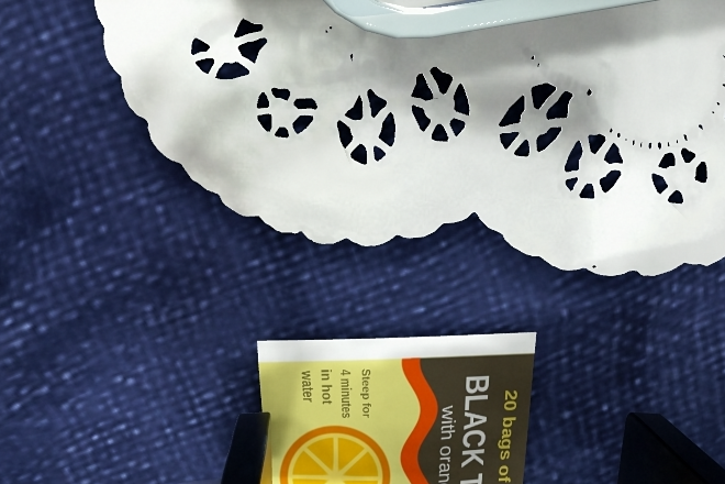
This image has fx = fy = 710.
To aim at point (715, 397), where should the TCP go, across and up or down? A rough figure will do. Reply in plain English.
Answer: The alignment correction needed for point (715, 397) in the gripper's own frame is 7 centimeters to the right and 1 centimeter up.
